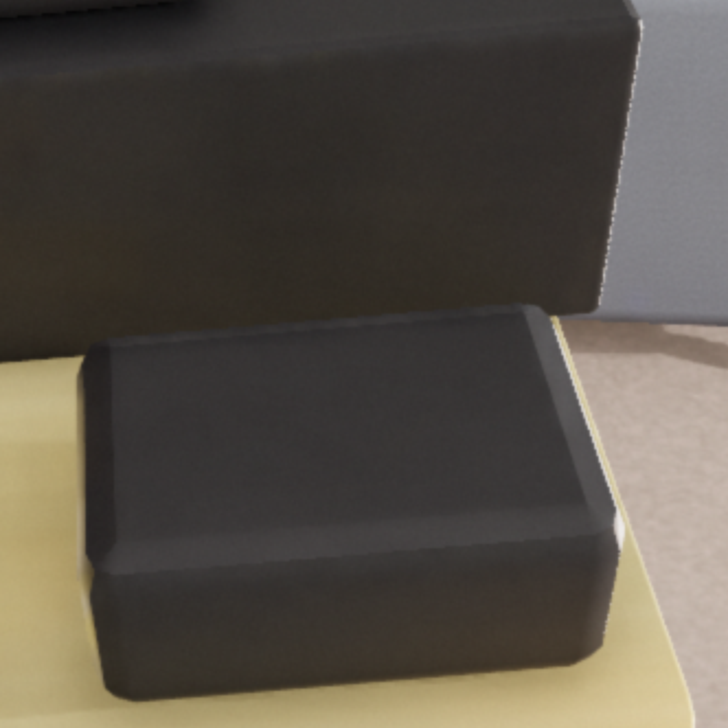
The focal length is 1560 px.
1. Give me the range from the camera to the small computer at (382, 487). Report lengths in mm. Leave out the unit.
299
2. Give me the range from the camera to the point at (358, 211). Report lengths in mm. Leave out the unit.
373
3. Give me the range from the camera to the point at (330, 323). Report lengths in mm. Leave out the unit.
337
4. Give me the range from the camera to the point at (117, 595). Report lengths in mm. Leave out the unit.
287
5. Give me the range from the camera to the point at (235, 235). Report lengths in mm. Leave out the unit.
373
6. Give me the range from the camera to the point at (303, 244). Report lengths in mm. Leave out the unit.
377
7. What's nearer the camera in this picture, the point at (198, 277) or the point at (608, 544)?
point at (608, 544)
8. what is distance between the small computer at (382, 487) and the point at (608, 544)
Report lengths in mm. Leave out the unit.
43
